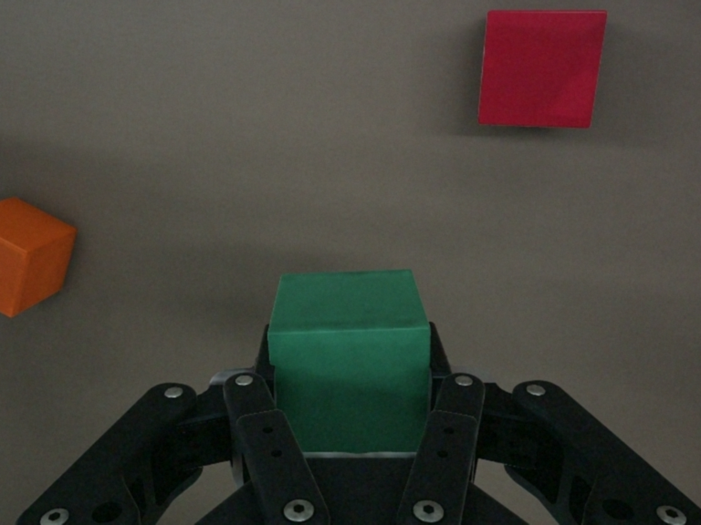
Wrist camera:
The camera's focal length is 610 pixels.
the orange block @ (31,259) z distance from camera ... 36.0cm
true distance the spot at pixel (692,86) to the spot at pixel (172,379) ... 35.6cm
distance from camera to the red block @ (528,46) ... 26.4cm
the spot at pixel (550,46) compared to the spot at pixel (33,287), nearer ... the spot at pixel (550,46)
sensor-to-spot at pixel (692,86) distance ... 30.1cm
